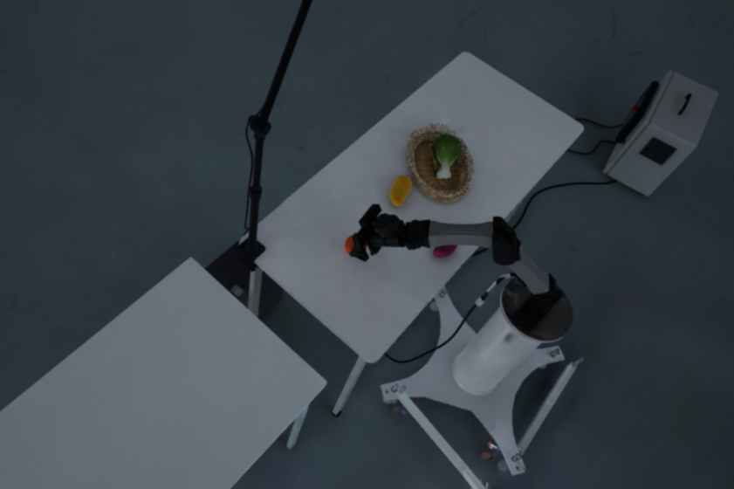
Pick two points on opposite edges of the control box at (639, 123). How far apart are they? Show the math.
Physical size ≈ 60.9 cm
Edges: (611, 178), (667, 71)
Size in the image = √((667 − 611)² + (178 − 71)²) = 121 px
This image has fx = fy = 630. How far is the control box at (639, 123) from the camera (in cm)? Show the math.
Distance from the camera = focal length × physical size / size in the image = 630 × 60.9 / 121 = 317.1 cm
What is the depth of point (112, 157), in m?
3.204
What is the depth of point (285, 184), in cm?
320.8
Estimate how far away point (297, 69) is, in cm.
367.5
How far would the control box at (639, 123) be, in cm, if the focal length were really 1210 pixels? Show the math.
Distance from the camera = focal length × physical size / size in the image = 1210 × 60.9 / 121 = 609.0 cm
